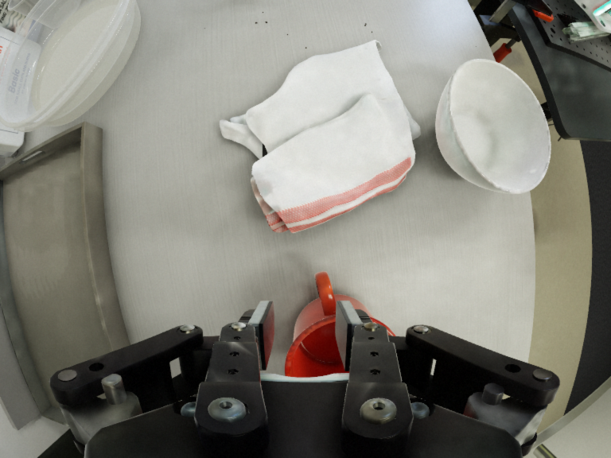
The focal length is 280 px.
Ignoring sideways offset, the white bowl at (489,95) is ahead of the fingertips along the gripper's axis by 3.7 inches.
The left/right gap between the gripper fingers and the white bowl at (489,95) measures 7.8 inches right.
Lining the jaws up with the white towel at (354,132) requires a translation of 1.7 inches right and 5.1 inches up.
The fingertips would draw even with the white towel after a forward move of 3.7 inches.
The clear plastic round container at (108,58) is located 13.2 inches from the end effector's fingertips.
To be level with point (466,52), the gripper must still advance 5.1 inches.
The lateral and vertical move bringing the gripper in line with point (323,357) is 0.8 inches right and 3.6 inches down.
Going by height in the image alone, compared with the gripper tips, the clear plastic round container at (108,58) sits higher.
